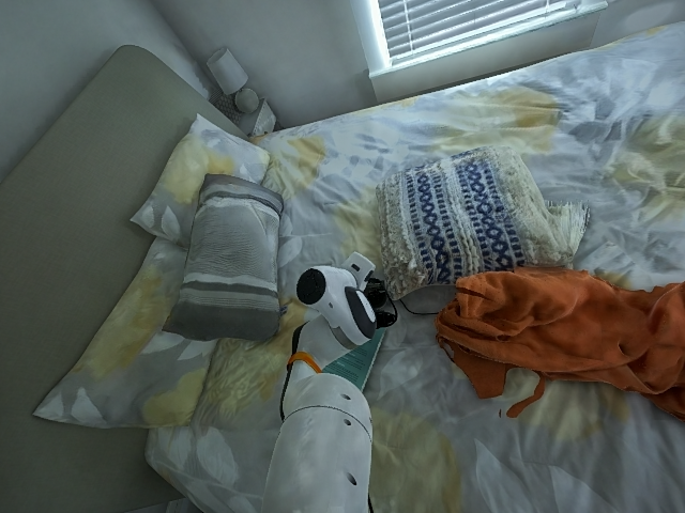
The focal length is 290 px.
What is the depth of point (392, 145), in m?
1.229
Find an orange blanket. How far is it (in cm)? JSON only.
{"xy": [629, 345], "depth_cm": 61.7}
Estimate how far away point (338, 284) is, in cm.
56.2
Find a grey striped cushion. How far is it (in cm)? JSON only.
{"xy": [230, 291], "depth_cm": 93.1}
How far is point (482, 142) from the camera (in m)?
1.072
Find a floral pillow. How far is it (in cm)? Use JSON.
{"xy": [194, 155], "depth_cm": 117.9}
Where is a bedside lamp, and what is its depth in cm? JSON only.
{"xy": [222, 60], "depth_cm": 154.6}
